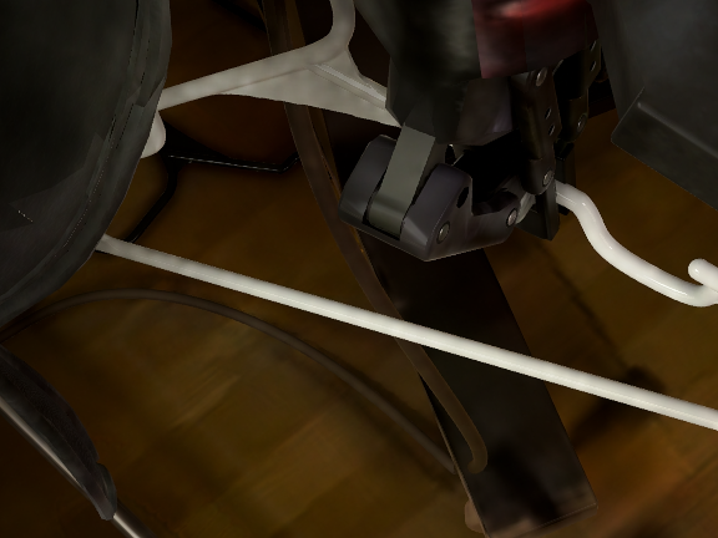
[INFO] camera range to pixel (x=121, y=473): 1.4 metres
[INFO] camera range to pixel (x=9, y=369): 0.8 metres
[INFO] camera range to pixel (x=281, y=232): 1.4 metres
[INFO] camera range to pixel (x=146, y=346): 1.4 metres
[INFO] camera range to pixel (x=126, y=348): 1.4 metres
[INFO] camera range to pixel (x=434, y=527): 1.3 metres
